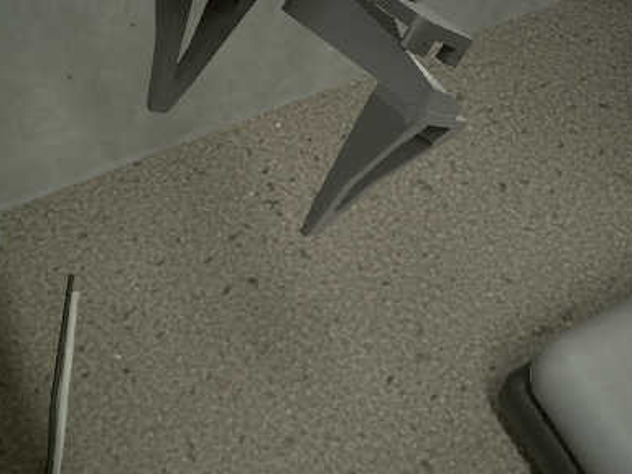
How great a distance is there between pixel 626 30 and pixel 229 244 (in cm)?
62.9

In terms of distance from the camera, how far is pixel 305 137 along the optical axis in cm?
127.8

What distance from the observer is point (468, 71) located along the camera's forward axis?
1339 mm

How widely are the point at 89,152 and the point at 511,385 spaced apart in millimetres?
554

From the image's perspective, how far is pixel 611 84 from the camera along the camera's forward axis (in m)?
1.338

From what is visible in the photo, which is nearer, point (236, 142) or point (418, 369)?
point (418, 369)

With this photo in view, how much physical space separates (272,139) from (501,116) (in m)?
0.297

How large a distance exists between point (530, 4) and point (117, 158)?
595 mm

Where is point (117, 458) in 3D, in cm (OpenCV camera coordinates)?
(-21.0, 23.4, 106.9)

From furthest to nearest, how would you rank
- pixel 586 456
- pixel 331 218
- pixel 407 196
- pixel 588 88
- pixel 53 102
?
pixel 588 88 > pixel 407 196 > pixel 53 102 > pixel 586 456 > pixel 331 218

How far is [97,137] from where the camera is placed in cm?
117.9

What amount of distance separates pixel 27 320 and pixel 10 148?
0.634 feet

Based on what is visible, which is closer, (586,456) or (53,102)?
(586,456)

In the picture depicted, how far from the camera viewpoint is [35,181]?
1.192m

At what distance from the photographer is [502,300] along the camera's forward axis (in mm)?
1178

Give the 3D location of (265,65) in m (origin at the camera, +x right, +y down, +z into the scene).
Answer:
(-0.060, -0.206, 1.214)

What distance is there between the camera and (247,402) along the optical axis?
1.105 meters

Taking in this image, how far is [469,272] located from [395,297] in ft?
0.312

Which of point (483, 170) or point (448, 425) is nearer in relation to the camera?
point (448, 425)

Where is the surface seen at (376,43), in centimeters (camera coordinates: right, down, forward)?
(2.2, -7.2, 37.4)

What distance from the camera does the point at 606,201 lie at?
49.18 inches

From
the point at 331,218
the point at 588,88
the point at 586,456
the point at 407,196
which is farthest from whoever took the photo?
the point at 588,88

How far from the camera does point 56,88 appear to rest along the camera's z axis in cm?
107.9
